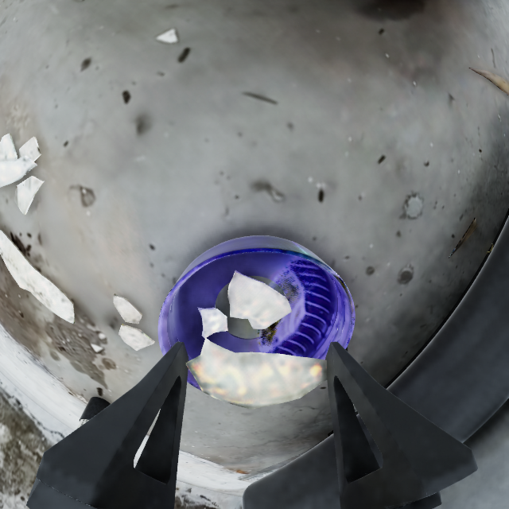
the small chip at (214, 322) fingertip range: 4.6 cm.
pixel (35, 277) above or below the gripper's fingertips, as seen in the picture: Above.
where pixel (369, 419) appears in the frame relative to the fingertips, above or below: Below.
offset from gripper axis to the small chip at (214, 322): Left 2.5 cm, then down 1.7 cm.
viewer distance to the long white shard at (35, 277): 13.4 cm.
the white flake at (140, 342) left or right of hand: Left.
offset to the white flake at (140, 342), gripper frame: Left 8.2 cm, then down 4.3 cm, then forward 3.5 cm.
